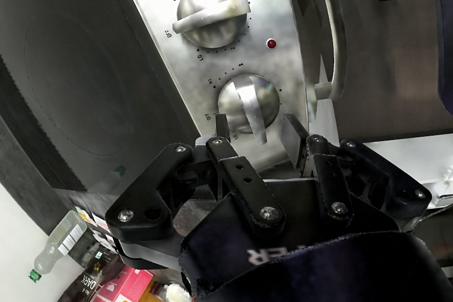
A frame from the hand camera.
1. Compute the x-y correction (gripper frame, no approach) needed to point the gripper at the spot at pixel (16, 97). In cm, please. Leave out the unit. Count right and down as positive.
-38.0, 2.4
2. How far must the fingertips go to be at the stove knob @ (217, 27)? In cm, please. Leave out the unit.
7.5
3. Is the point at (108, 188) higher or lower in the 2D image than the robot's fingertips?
lower
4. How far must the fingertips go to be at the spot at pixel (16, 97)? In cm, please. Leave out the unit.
43.2
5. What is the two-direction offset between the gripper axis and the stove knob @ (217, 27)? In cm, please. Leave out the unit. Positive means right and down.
-2.4, -6.6
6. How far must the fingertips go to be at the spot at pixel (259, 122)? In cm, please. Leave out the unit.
1.1
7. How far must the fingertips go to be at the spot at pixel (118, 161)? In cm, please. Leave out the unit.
21.8
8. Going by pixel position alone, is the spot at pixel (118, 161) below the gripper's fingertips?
yes
